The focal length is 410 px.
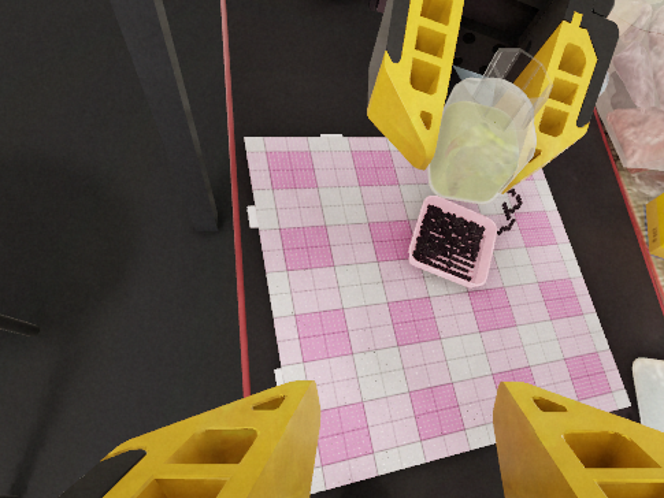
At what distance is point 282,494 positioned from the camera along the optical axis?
0.214ft

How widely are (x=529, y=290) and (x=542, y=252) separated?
0.112 feet

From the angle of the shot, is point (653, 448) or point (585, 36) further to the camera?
point (585, 36)

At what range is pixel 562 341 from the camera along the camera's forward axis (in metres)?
0.235

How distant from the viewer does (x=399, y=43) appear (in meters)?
0.162

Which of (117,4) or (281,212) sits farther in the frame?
(117,4)

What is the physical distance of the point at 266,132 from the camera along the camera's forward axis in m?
0.288

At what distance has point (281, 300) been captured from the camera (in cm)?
23.0

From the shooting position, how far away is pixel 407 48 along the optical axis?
0.162 meters

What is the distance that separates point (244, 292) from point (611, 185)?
29.5 centimetres

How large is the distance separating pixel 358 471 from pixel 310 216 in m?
0.148

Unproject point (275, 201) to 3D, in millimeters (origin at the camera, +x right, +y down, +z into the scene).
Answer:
(-29, -23, 260)

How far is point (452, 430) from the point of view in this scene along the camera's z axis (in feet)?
0.663

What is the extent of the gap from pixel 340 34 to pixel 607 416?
0.335 metres

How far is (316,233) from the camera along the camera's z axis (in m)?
0.253

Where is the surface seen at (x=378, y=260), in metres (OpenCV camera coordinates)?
(0.032, 0.010, 0.248)
